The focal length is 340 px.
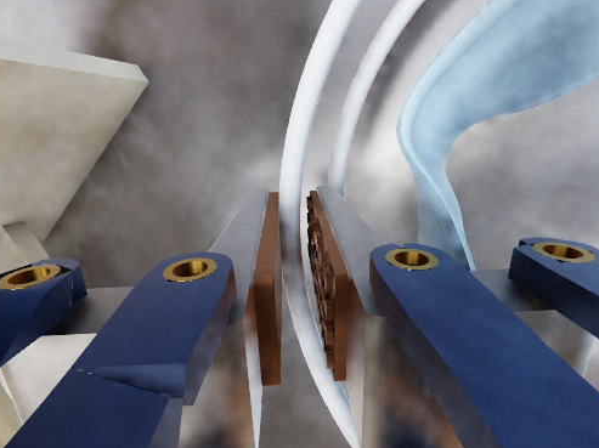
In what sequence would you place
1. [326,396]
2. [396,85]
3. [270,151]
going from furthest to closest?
[270,151] > [396,85] > [326,396]

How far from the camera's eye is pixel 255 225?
6.7 centimetres

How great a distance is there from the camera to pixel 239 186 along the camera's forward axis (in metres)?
0.164

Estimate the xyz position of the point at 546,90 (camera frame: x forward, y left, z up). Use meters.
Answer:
(0.071, -0.052, 0.028)

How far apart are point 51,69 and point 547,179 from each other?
185 millimetres

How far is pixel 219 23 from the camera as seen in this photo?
0.476ft

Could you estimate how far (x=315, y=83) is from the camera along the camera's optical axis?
2.95 inches

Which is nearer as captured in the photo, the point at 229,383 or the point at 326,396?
the point at 229,383

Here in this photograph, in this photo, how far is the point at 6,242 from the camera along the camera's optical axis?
0.199 meters

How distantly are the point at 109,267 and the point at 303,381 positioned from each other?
14.6cm

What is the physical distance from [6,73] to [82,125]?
4.7 cm

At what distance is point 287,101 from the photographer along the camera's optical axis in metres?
0.142

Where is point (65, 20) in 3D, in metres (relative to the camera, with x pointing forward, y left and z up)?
(0.181, 0.127, 0.111)

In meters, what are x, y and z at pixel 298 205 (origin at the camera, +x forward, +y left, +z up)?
(0.083, 0.000, 0.005)

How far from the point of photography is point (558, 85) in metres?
0.070

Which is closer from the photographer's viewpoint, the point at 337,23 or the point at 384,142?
the point at 337,23

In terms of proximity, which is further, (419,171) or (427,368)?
(419,171)

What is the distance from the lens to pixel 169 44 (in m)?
0.158

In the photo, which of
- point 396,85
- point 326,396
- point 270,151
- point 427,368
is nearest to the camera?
point 427,368

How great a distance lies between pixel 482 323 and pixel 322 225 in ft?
0.141

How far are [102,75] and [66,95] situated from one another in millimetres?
17

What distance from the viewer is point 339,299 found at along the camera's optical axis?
0.050 meters
